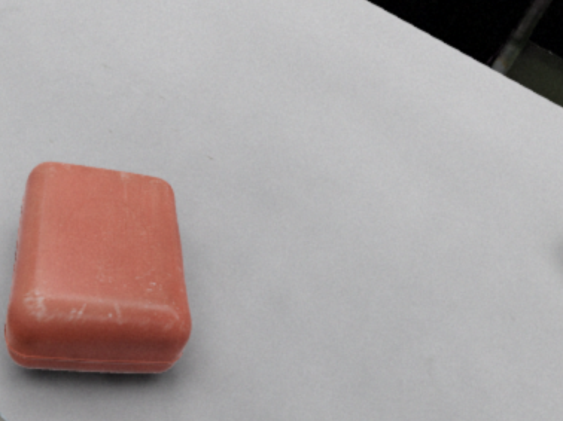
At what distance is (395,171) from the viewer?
356 mm

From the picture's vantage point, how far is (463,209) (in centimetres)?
35.0

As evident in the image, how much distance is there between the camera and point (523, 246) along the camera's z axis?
0.34 meters

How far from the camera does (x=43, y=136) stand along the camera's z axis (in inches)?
10.65

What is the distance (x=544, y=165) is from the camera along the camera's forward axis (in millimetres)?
433

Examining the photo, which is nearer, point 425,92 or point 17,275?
point 17,275

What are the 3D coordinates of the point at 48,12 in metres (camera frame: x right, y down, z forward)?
(-0.138, -0.117, 0.361)

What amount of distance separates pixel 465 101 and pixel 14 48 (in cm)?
31.9

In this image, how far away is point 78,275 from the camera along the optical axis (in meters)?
0.18

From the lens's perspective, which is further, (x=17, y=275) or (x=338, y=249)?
(x=338, y=249)

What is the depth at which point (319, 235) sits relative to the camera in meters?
0.28

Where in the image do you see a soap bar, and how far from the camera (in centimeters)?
(87, 252), 18.6 centimeters

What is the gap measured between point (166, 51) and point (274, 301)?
19.9 cm

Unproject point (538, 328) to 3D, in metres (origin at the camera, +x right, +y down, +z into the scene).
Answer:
(0.118, 0.055, 0.288)

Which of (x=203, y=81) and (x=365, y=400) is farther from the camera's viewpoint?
(x=203, y=81)

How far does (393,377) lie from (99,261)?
4.71 inches

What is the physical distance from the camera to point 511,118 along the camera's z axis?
48.1 centimetres

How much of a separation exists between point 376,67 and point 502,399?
0.29 meters
